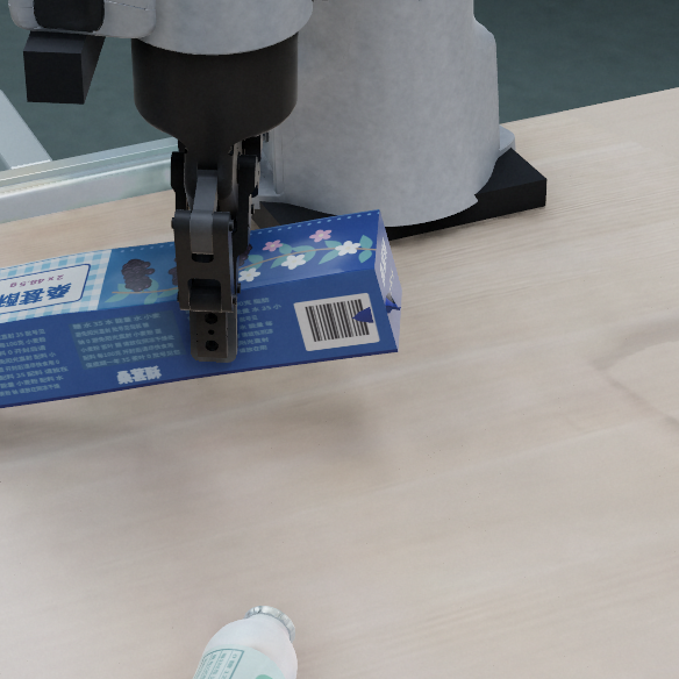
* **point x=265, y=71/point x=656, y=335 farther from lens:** point x=656, y=335
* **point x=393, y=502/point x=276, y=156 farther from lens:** point x=276, y=156
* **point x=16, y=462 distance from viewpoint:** 1058 millimeters
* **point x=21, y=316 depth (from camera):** 1008 millimeters
